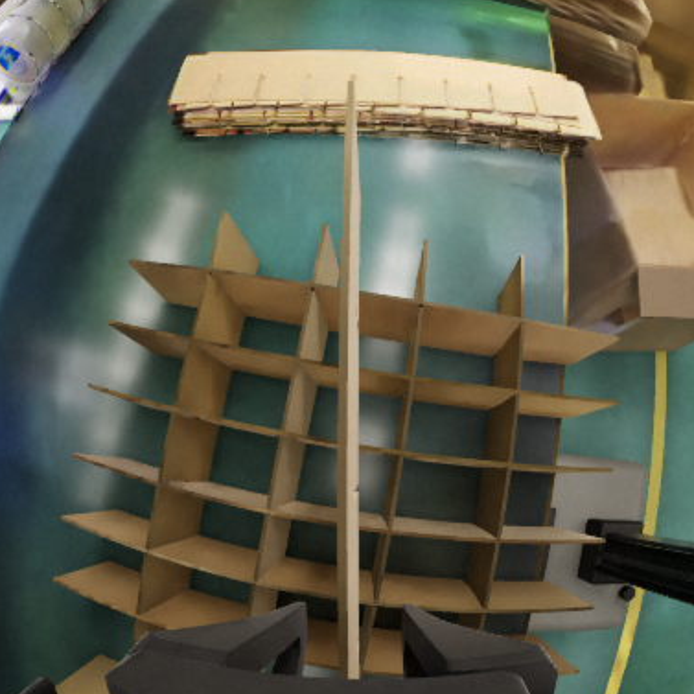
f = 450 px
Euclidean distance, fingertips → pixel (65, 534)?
About 40.9 cm
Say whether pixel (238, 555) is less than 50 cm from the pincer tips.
Yep
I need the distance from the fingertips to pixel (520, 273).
About 30.2 cm
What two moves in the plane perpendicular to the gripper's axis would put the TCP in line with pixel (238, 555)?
10.8 cm left and 7.9 cm down
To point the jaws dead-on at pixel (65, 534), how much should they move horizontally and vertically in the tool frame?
31.3 cm left and 10.3 cm down
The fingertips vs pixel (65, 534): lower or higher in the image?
Lower
